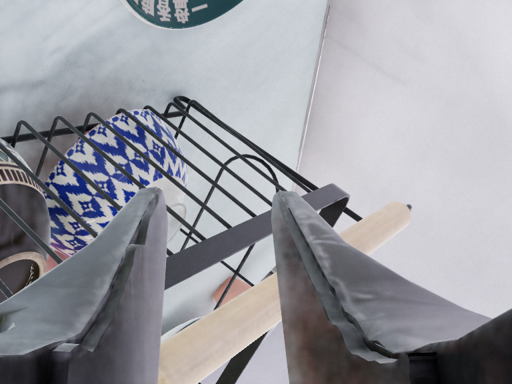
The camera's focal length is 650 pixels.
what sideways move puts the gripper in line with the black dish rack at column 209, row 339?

left: 4 mm

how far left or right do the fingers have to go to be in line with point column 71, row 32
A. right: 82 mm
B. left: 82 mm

B.

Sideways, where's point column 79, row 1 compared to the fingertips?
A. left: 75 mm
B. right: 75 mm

A.

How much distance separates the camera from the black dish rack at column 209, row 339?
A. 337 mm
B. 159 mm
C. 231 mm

C.

